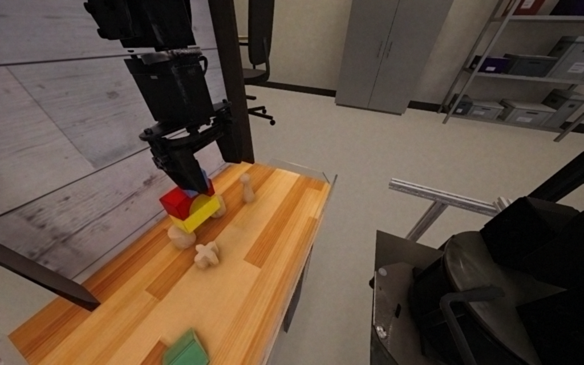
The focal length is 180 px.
**Question:** Measure how far the wooden cylinder at (185,240) and the red bridge block at (182,206) are from each other. Use a full sentence.
**Answer:** From the wooden cylinder at (185,240) to the red bridge block at (182,206) it is 6.5 centimetres.

**Question:** Camera-to-wooden cylinder at (185,240) range? Use a full sentence.
**Answer:** Looking through the camera, the wooden cylinder at (185,240) is about 25.8 centimetres away.

**Question:** In this image, which is closer: the spot at pixel (183,82) or the red bridge block at (182,206)? Use a full sentence.
**Answer:** Looking at the spot at pixel (183,82) and the red bridge block at (182,206), the camera sits closer to the spot at pixel (183,82).

**Question:** For this photo, is the spot at pixel (414,303) or the yellow block at (200,207) closer to the camera? Use a full sentence.
**Answer:** Of the spot at pixel (414,303) and the yellow block at (200,207), the camera is closer to the spot at pixel (414,303).

**Question:** What's the spatial distance between the yellow block at (200,207) and the spot at pixel (151,130)? Use a full sentence.
**Answer:** A string stretched from the yellow block at (200,207) to the spot at pixel (151,130) would measure 15.3 centimetres.

**Question:** What's the z-distance of the wooden cross block at (202,262) from the camera? Use a full sentence.
**Answer:** The wooden cross block at (202,262) appears at a camera distance of 23.6 centimetres.

